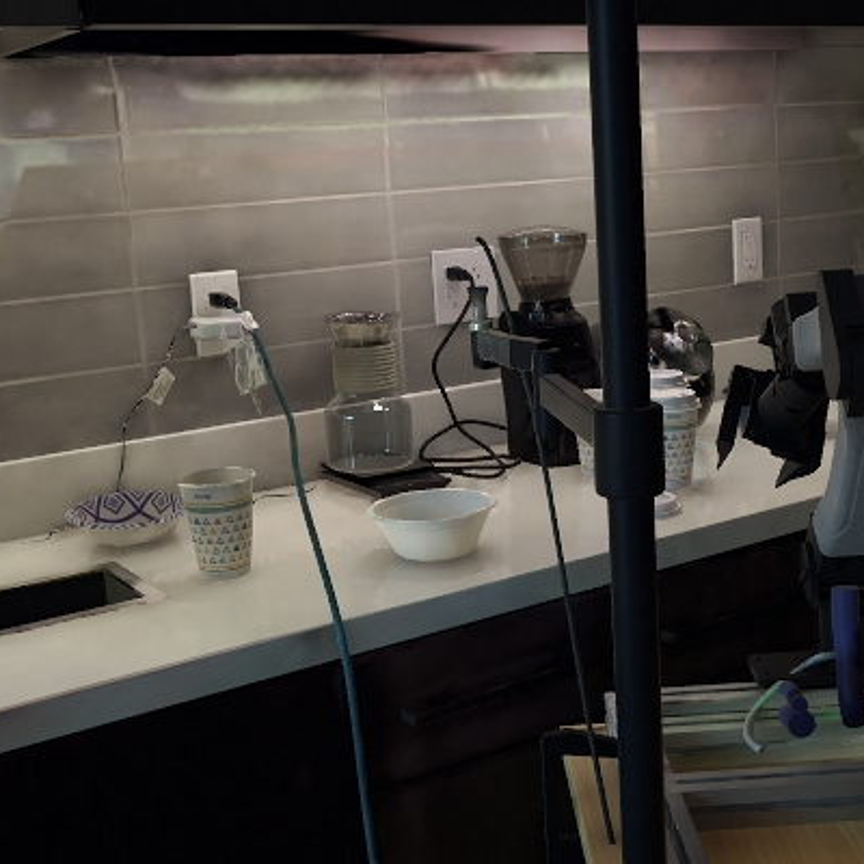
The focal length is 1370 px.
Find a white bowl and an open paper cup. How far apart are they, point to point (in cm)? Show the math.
White bowl: at (420, 536), depth ≈ 155.6 cm
Open paper cup: at (232, 506), depth ≈ 153.9 cm
Offset across the image ≈ 21.2 cm
Depth offset = 155.6 - 153.9 = 1.7 cm
Distance = √(offset across the image² + depth offset²) = √(21.2² + 1.7²) = 21.3 cm
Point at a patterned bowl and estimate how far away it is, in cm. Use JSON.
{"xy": [119, 513], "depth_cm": 181.3}
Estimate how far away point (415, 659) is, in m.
1.453
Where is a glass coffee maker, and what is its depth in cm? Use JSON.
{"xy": [379, 437], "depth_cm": 191.9}
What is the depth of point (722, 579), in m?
1.693
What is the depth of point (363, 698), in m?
1.423
